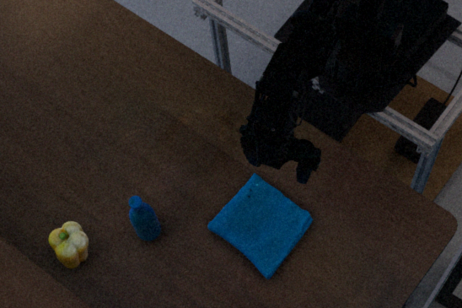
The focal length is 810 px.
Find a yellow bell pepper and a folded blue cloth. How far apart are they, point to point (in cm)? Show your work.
Yellow bell pepper: at (69, 243), depth ≈ 108.1 cm
Folded blue cloth: at (249, 218), depth ≈ 110.5 cm
Gap in the image plane ≈ 24.5 cm
Depth gap = 110.5 - 108.1 = 2.4 cm
Total distance = sqrt(gap in the image plane^2 + depth gap^2) = sqrt(24.5^2 + 2.4^2) = 24.6 cm
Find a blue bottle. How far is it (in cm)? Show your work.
Location: (137, 211)
Opposite edges: (131, 223), (155, 212)
Size in the image = sqrt((155 - 131)^2 + (223 - 212)^2) = 26 px
Physical size ≈ 3.4 cm
Depth = focal length * physical size / size in the image = 810 * 3.4 / 26 = 105.9 cm
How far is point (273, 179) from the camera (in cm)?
113.8
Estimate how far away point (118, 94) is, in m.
1.217
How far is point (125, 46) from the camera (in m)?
1.249
